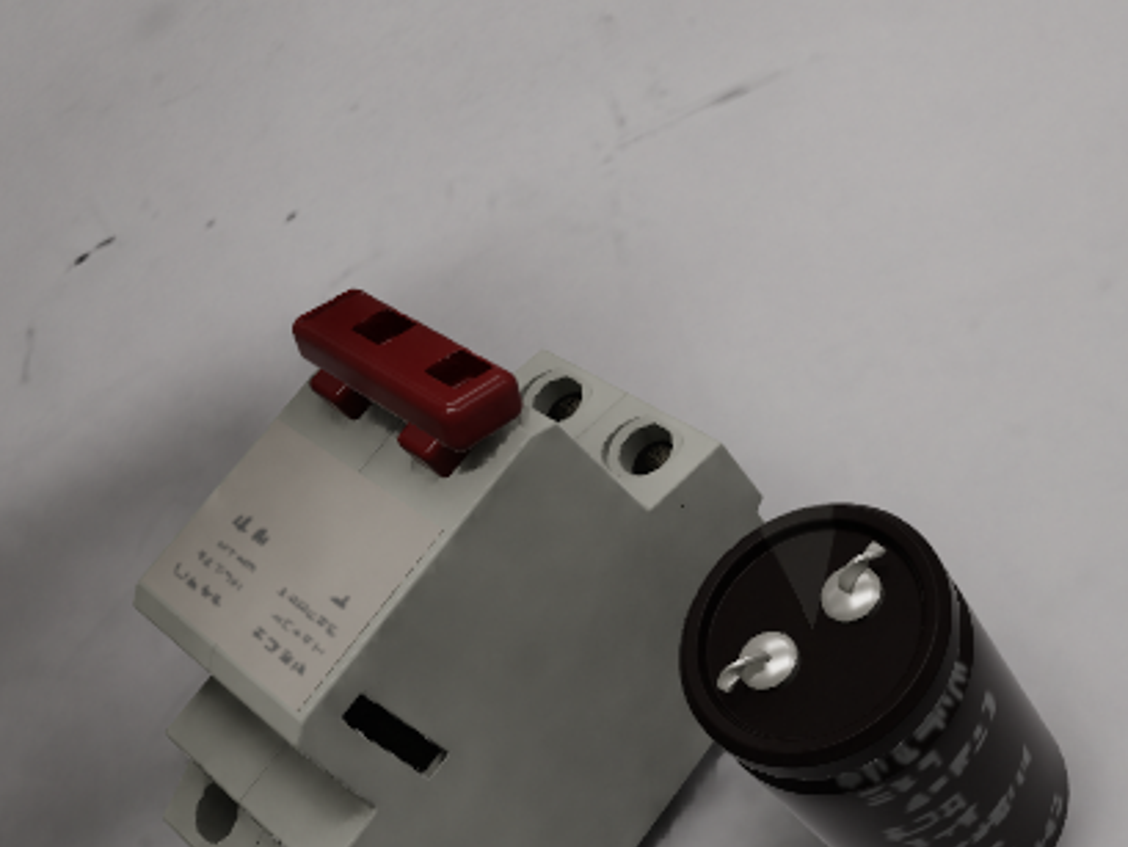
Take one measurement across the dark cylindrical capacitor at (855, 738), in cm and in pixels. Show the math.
Real size ≈ 2.7 cm
Edges: (786, 808), (976, 618)
Size in pixels = √((976 − 786)² + (808 − 618)²) = 269 px
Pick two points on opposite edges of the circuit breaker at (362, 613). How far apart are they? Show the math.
Real size ≈ 6.7 cm
Edges: (194, 513), (672, 799)
Size in pixels = √((672 − 194)² + (799 − 513)²) = 557 px
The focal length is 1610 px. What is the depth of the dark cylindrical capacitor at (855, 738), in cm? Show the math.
Distance = focal length × real size / size in pixels = 1610 × 2.7 / 269 = 16.2 cm
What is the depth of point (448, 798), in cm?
17.3
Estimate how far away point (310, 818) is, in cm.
16.9
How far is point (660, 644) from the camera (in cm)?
19.0
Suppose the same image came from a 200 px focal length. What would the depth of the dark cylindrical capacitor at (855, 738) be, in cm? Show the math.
Distance = focal length × real size / size in pixels = 200 × 2.7 / 269 = 2.0 cm
